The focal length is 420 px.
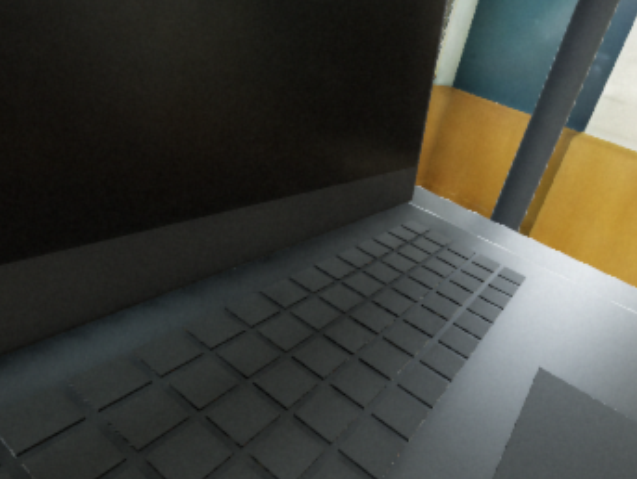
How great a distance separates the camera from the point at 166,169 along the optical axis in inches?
6.68

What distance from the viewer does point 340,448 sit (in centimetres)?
13.6

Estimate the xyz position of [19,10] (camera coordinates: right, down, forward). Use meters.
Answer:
(-0.069, -0.058, 0.126)

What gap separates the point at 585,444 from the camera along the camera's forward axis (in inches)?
5.77

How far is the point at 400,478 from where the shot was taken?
13.0 cm

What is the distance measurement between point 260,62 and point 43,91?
0.079 metres

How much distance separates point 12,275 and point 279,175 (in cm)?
10.7

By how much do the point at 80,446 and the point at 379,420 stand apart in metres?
0.086

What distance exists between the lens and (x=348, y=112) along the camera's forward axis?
238 mm

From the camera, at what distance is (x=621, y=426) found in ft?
0.513

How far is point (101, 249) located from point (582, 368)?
0.699 feet

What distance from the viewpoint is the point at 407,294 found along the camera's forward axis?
21.9cm

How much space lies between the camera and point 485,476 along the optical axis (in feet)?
0.434

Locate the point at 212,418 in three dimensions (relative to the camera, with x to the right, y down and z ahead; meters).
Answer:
(-0.027, 0.055, 0.141)

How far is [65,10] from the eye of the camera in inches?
5.20

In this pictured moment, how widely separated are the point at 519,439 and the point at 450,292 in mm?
93

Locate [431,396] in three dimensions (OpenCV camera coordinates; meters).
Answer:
(0.049, 0.061, 0.159)
